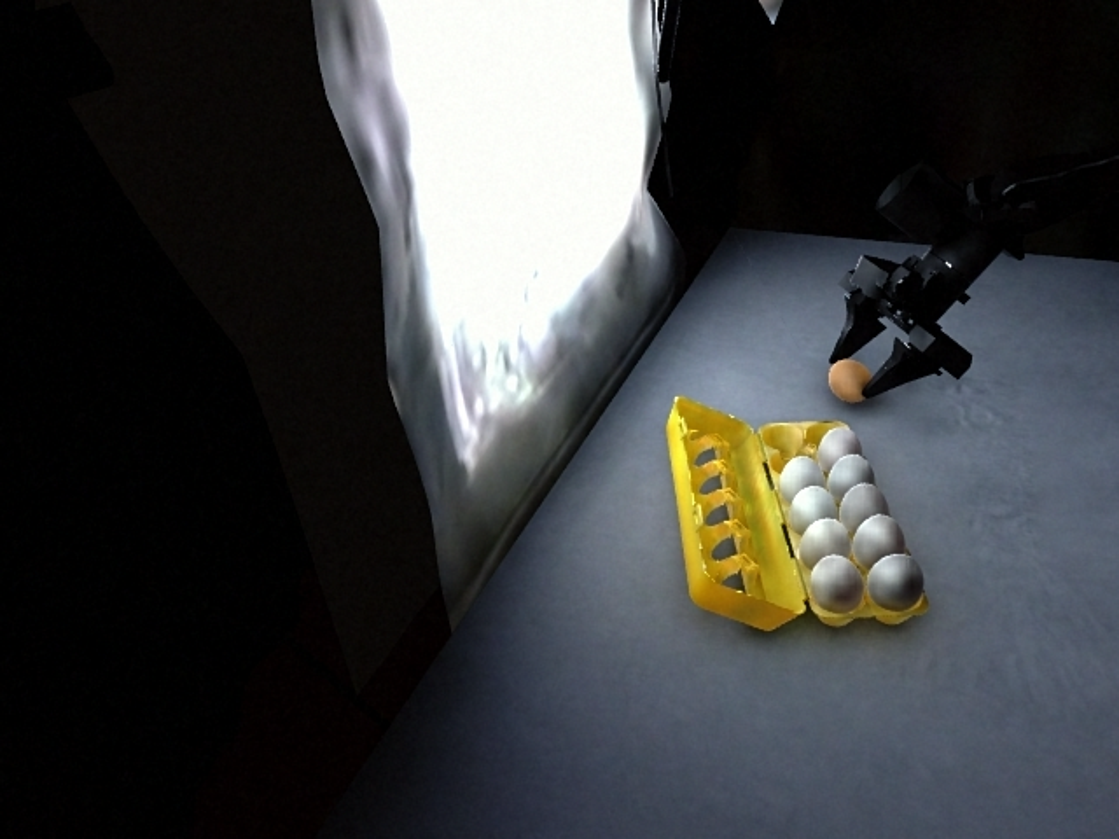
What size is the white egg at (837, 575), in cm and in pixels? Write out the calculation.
True size ~ 4.6 cm
Edges: (837, 555), (837, 613)
Size in pixels = 613 - 555 = 58 px
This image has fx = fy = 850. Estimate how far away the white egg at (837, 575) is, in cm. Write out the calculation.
Depth = focal length * true size / size in pixels = 850 * 4.6 / 58 = 67.4 cm
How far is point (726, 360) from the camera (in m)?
1.05
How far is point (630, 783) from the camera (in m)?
0.59
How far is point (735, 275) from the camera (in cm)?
124.3
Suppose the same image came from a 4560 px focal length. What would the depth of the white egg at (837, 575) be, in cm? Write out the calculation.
Depth = focal length * true size / size in pixels = 4560 * 4.6 / 58 = 361.7 cm
